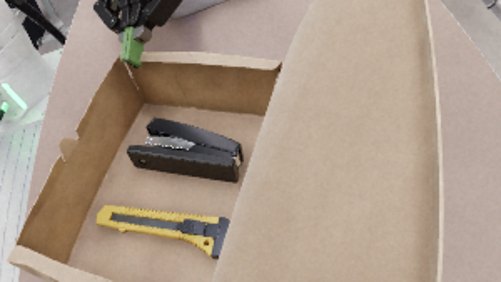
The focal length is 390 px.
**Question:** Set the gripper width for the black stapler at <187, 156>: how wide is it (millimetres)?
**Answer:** 51 mm.

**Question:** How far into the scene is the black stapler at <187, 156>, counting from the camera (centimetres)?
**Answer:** 36.1 cm.

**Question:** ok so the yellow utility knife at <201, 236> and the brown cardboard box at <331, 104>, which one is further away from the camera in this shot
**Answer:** The yellow utility knife.

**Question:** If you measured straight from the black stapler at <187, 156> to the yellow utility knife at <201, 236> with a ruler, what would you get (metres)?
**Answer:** 0.078 m.

